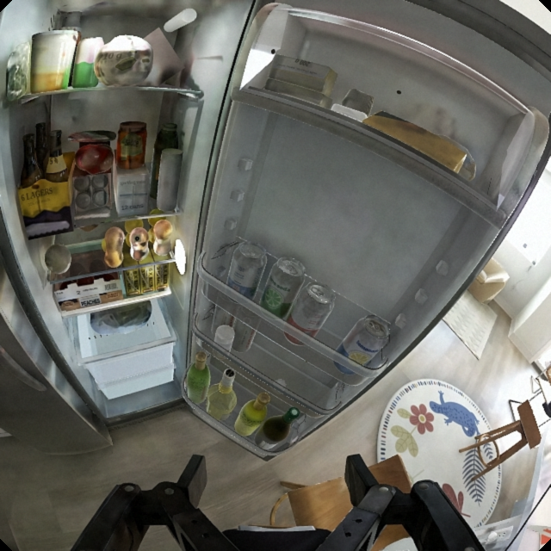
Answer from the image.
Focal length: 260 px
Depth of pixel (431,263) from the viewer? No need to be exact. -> 39 centimeters
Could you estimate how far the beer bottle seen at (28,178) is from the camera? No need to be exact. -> 35 centimeters
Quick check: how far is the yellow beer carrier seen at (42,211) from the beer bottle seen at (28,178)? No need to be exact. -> 8 centimeters
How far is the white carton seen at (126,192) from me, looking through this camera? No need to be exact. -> 55 centimeters
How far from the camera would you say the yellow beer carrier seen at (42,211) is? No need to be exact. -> 41 centimeters
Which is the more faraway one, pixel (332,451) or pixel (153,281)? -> pixel (332,451)
